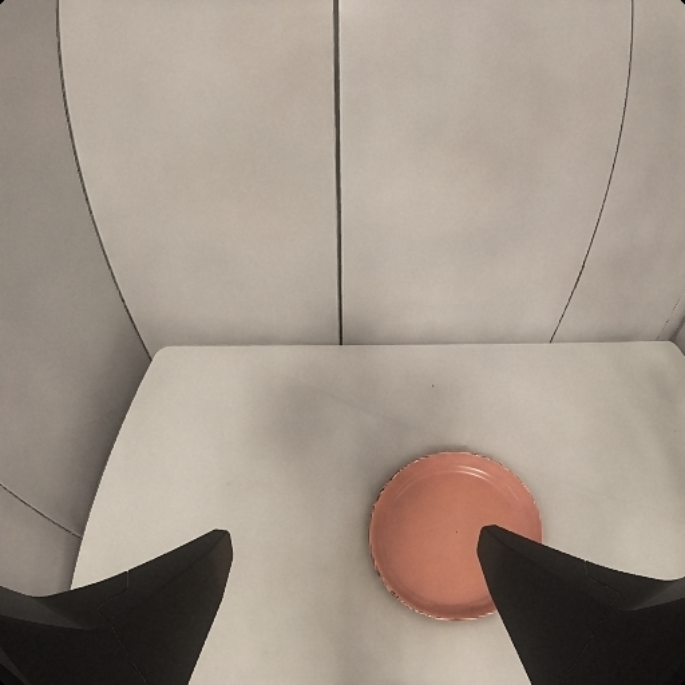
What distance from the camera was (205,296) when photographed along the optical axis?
19.72 inches

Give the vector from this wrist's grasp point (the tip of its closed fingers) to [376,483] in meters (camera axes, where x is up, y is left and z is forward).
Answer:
(-0.109, -0.037, 0.289)

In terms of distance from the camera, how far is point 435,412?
0.446m

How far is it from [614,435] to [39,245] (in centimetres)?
87.8

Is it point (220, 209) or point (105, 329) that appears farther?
point (105, 329)

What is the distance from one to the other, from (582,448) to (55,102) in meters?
0.913

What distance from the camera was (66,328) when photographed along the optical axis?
0.354 meters

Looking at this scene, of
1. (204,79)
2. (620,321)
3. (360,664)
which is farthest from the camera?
(620,321)

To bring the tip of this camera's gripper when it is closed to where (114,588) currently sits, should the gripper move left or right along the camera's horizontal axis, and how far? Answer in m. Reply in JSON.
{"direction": "left", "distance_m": 0.047}

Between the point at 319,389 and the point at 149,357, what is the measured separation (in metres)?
0.400

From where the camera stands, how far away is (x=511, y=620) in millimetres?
54

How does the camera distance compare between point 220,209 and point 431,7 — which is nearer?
point 431,7

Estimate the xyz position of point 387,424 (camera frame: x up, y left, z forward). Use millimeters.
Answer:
(-110, -60, 433)

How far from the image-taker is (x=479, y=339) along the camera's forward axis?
54.4 centimetres

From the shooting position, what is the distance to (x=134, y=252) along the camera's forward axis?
44.9cm

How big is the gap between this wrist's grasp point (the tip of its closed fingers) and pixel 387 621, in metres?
0.280

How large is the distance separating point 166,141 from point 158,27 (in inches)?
6.36

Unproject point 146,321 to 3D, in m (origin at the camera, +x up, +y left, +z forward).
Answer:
(0.039, 0.369, 0.549)

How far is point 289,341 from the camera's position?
1.815ft

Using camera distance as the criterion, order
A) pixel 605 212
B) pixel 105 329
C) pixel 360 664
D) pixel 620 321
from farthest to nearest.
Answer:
pixel 620 321, pixel 105 329, pixel 605 212, pixel 360 664

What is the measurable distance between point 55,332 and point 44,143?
0.864 feet

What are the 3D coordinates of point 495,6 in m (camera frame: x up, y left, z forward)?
(0.381, -0.174, 0.205)

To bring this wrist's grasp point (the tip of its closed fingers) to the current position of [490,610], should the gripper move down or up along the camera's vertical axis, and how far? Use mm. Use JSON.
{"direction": "down", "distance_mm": 206}

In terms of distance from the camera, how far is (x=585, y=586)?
3.8cm

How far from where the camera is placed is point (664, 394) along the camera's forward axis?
43.9cm

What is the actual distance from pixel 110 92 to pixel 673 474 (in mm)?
1016
